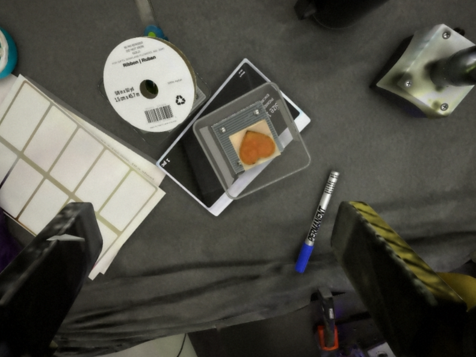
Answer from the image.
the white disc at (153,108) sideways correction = 7 centimetres to the left.
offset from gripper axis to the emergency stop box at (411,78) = 22 centimetres to the right / 3 centimetres up.
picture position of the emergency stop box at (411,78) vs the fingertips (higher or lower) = Higher.
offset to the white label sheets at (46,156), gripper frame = 26 centimetres to the left / 9 centimetres down / 27 centimetres forward.
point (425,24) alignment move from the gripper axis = 27 centimetres to the right / 9 centimetres up.
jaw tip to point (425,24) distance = 39 centimetres.
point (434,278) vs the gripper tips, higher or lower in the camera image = Lower.
